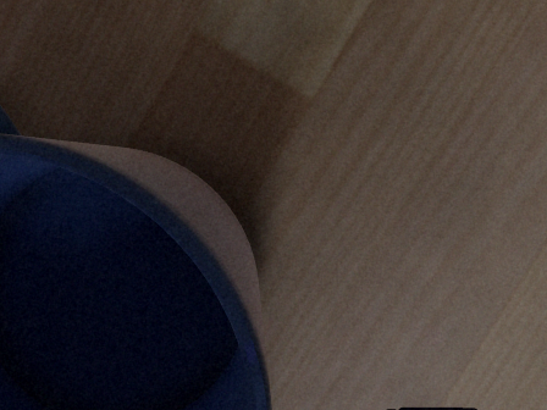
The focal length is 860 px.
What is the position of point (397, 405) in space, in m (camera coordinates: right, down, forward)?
(0.033, 0.054, 0.232)

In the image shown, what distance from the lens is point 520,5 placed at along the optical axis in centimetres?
22.0

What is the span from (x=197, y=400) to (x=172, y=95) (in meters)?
0.080

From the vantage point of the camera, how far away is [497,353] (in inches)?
9.05

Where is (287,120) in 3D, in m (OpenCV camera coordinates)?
(0.004, -0.022, 0.225)

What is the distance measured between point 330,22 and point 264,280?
0.228 feet

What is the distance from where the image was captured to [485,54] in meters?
0.222

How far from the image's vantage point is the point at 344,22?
22.2 cm

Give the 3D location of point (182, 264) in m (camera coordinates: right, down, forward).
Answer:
(-0.024, 0.016, 0.226)

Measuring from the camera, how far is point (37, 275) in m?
0.227

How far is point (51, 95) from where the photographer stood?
0.739 feet

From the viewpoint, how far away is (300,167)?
226 mm

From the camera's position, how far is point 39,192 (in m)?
0.225

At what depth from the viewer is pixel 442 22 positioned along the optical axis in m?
0.221
